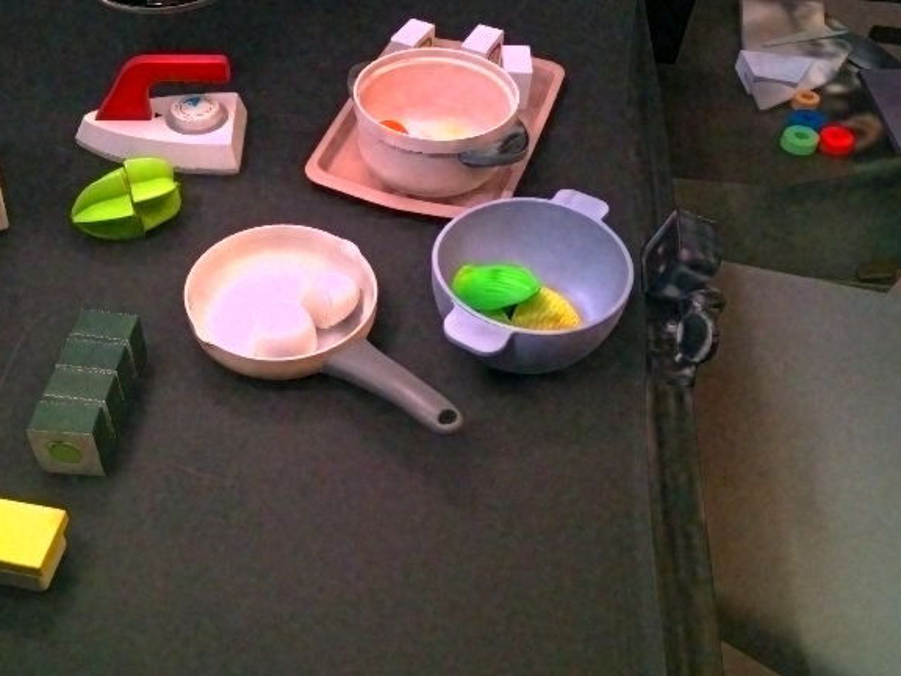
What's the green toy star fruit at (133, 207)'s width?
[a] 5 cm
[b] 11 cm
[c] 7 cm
a
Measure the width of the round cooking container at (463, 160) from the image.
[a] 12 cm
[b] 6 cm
a
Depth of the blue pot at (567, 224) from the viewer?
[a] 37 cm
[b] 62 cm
b
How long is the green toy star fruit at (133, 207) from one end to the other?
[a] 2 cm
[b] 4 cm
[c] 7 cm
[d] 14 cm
c
